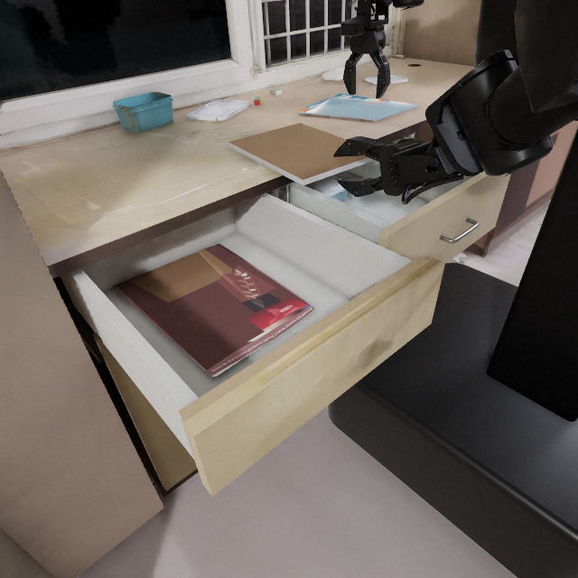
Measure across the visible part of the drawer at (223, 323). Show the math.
True span ≈ 39.3 cm
Edges: (136, 386), (350, 232)
Span in pixels = √((350 - 136)² + (386 - 232)²) = 264 px
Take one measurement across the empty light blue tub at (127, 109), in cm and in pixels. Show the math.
True span ≈ 13.6 cm
Edges: (119, 118), (172, 105)
Span in pixels = √((172 - 119)² + (118 - 105)²) = 55 px
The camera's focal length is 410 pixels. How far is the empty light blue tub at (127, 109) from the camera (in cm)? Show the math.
Distance from the camera = focal length · true span / span in pixels = 410 · 13.6 / 55 = 101.4 cm
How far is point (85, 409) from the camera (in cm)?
72.0
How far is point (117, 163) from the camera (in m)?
0.880
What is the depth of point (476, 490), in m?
0.766
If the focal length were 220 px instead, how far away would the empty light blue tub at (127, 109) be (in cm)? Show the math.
Distance from the camera = focal length · true span / span in pixels = 220 · 13.6 / 55 = 54.4 cm
